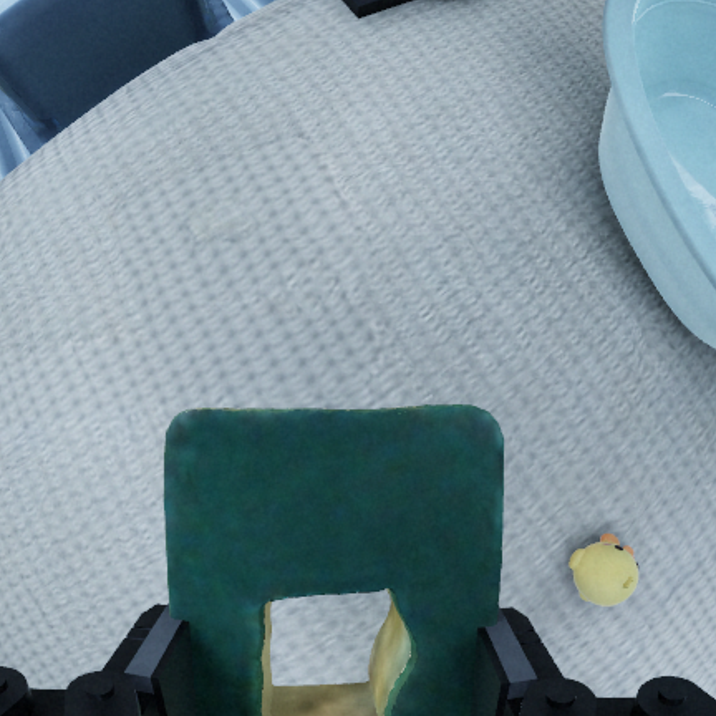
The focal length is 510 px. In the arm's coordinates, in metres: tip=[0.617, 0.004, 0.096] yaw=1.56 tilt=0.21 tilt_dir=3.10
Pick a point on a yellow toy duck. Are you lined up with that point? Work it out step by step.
Yellow toy duck: at (612, 570)
Where the gripper would land: (339, 530)
Gap right in the picture ≈ 0.122 m
Gap up in the picture ≈ -0.021 m
Picture right, in the arm's axes = (cos(yaw), sin(yaw)) = (cos(1.56), sin(1.56)) = (0.011, 1.000)
Picture up, in the arm's axes = (-sin(yaw), cos(yaw)) = (-1.000, 0.011)
Move = gap right * picture right + gap up * picture up = 0.122 * (0.011, 1.000) + (-0.021) * (-1.000, 0.011) = (0.022, 0.122) m
New position = tip + move = (0.617, 0.004) + (0.022, 0.122) = (0.639, 0.126) m
Length of the move = sqrt(0.022^2 + 0.122^2) = 0.124 m
Lined up (within 0.02 m)? 0.124 >= 0.02, so no
